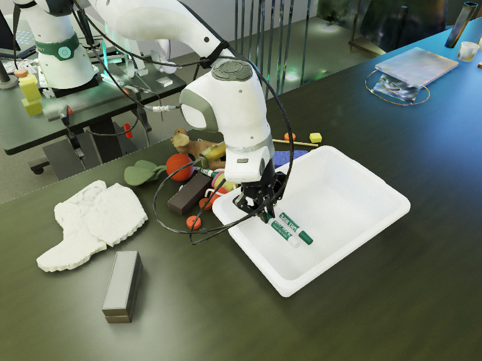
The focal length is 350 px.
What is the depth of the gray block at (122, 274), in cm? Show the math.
Actual size ~ 13.1 cm
Edge pixels: (114, 315), (127, 250)
Size in pixels = sqrt((127 - 114)**2 + (315 - 250)**2) = 66 px
Distance from the camera = focal length * actual size / size in pixels = 350 * 13.1 / 66 = 69.5 cm
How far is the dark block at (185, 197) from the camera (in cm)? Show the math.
Actual size ~ 13.2 cm
Edge pixels: (173, 211), (207, 176)
Size in pixels = sqrt((207 - 173)**2 + (211 - 176)**2) = 49 px
Distance from the camera = focal length * actual size / size in pixels = 350 * 13.2 / 49 = 94.3 cm
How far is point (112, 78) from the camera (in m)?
0.776
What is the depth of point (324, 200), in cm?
89.8
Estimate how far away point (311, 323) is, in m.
0.670
